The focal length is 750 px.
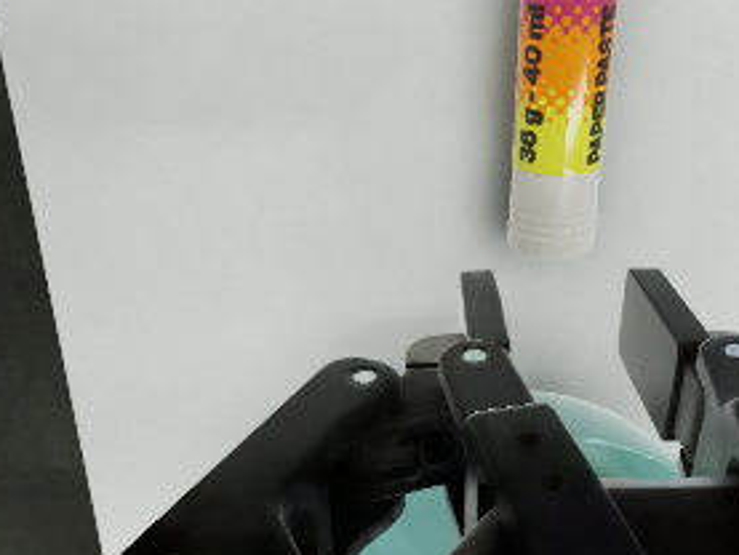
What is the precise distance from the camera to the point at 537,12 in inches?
8.88

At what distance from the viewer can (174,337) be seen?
0.967 feet

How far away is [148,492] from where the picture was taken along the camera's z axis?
1.067 ft

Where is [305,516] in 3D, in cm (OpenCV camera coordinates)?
(-0.8, 3.3, 10.2)

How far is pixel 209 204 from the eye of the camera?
0.27 meters

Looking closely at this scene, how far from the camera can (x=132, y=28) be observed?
9.87 inches

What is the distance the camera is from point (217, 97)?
259 mm

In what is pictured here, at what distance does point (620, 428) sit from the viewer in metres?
0.25

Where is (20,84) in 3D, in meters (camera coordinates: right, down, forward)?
(-0.109, -0.059, 0.257)

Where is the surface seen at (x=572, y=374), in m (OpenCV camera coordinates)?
(0.086, 0.042, 0.304)

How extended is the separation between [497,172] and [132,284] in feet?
0.46

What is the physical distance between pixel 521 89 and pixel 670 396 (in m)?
0.13

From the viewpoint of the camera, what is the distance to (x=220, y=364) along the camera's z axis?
0.30 m

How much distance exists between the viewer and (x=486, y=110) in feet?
0.86

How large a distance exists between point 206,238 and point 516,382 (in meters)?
0.19
